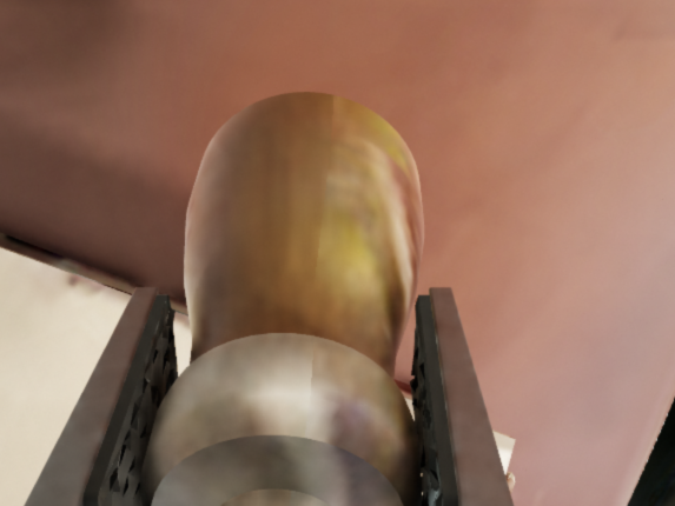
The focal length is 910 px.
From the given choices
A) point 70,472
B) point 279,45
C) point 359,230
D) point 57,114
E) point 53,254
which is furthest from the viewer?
point 53,254

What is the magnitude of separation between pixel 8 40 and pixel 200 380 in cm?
43.5

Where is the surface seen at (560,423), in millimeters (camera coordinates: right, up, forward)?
(142, -108, 575)

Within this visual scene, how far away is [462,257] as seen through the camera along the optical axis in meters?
0.53

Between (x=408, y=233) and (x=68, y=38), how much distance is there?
0.38 metres

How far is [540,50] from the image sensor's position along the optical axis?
18.63 inches

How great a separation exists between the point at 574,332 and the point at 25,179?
0.34 metres

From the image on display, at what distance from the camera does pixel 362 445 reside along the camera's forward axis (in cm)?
12.5

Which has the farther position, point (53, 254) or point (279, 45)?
point (53, 254)

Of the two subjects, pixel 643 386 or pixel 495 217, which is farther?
pixel 643 386

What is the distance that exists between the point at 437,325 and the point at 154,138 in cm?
40.2

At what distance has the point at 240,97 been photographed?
507 millimetres

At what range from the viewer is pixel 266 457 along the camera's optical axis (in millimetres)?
124

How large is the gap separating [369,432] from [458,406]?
14 millimetres

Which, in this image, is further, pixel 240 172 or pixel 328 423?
pixel 240 172

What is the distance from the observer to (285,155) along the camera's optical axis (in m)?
0.18

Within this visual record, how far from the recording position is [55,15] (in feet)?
1.64

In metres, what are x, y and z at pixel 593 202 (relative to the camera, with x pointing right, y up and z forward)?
(0.143, 0.028, 0.506)

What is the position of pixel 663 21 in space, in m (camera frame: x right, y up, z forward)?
(0.166, 0.118, 0.458)

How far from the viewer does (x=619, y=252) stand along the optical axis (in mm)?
518

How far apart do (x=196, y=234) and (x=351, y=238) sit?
0.03 m

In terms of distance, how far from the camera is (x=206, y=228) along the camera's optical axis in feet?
0.57

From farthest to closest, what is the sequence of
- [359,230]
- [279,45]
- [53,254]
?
[53,254], [279,45], [359,230]
